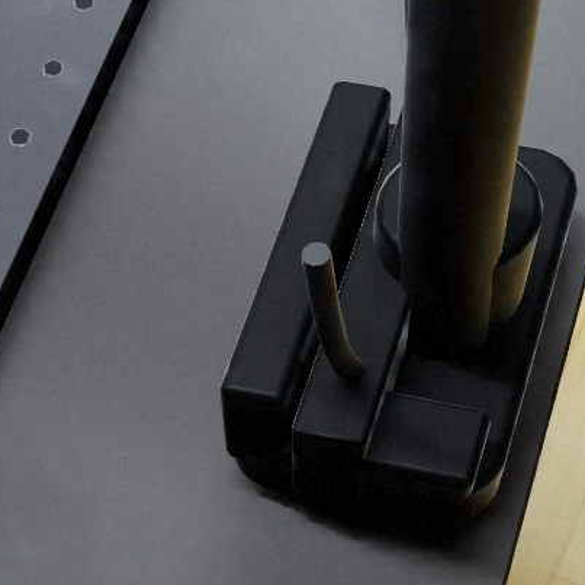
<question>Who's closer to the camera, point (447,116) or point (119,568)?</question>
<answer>Closer: point (447,116)</answer>
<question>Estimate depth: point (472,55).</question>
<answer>It's roughly 29.8 centimetres from the lens.</answer>
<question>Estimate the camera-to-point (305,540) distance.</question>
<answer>That's 40.9 centimetres.</answer>
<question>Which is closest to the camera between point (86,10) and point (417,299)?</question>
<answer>Point (417,299), it seems.</answer>
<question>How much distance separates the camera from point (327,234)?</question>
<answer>Approximately 39.0 centimetres.</answer>
